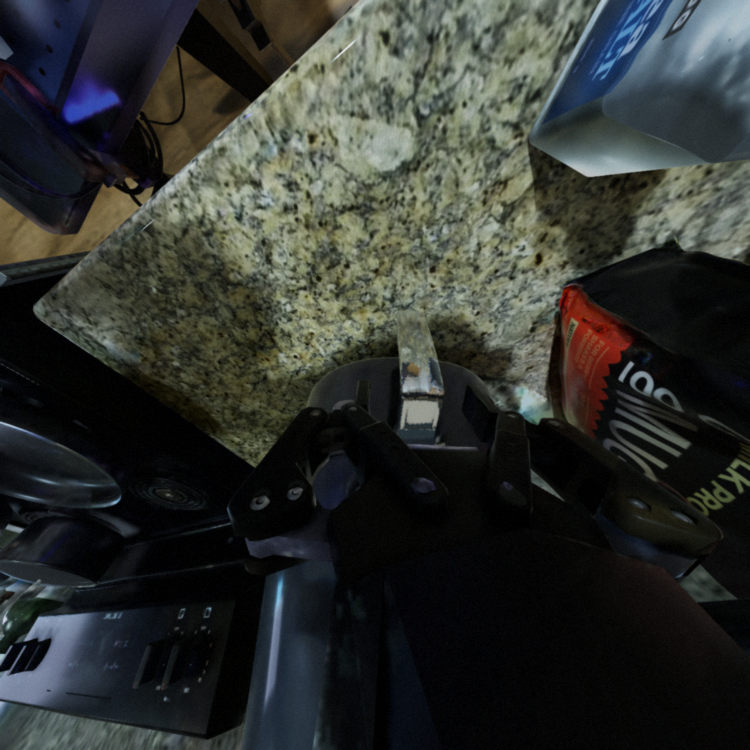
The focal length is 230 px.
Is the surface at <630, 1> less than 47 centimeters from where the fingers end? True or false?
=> true
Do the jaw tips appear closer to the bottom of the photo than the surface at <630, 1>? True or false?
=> true
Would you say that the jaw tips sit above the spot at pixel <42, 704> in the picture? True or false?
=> true
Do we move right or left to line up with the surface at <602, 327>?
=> right
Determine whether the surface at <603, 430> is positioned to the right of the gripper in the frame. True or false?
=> true
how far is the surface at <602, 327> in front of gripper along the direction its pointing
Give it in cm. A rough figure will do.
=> 7 centimeters
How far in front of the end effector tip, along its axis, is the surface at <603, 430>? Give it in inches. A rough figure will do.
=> 3 inches
